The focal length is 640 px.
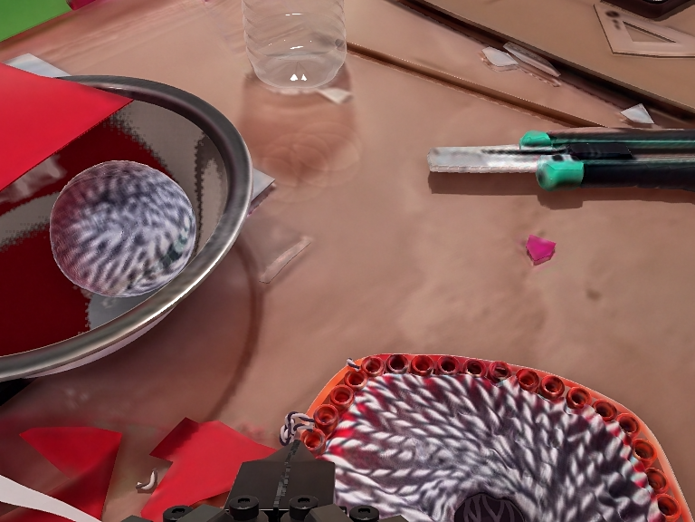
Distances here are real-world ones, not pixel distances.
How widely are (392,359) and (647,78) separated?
25.1 cm

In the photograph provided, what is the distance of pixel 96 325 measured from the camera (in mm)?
254

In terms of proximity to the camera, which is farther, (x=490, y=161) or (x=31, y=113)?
(x=490, y=161)

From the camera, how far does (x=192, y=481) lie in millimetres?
213

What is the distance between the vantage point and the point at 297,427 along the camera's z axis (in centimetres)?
20.5

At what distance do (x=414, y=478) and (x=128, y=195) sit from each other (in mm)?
139

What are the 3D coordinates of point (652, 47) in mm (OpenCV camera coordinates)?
(185, -129, 389)

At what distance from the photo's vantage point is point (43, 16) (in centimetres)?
44.1

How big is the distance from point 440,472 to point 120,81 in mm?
228

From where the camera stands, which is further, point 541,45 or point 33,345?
point 541,45

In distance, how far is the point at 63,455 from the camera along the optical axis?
8.75 inches

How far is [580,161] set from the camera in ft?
1.01

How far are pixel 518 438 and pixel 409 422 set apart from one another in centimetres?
3.5

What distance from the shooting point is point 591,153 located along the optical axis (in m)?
0.31

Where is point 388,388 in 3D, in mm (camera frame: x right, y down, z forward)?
(14, 43, 218)

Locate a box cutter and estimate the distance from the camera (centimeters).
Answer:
(548, 159), 30.8 centimeters

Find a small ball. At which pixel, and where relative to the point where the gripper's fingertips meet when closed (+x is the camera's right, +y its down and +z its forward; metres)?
(121, 241), offset (-0.065, -0.066, 0.022)

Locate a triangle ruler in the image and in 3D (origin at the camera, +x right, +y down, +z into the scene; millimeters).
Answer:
(618, 40), at (167, -136, 396)

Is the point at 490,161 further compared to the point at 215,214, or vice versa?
the point at 490,161

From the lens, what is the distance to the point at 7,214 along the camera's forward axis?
11.75 inches

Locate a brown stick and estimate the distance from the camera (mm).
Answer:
(376,54), 404 mm
